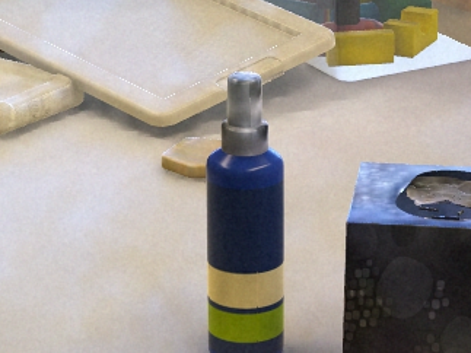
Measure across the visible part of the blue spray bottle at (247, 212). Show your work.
Real size ≈ 4.9 cm
Endpoints: (207, 212), (283, 212)
Apparent size = 283 − 207 = 76 px
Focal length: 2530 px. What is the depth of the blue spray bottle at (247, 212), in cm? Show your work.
Distance from the camera = focal length × real size ÷ apparent size = 2530 × 4.9 ÷ 76 = 163.1 cm
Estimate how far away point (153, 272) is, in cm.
180.4
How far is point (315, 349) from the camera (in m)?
1.672
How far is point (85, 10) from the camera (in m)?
2.256
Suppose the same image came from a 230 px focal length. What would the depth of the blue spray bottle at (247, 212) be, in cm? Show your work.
Distance from the camera = focal length × real size ÷ apparent size = 230 × 4.9 ÷ 76 = 14.8 cm
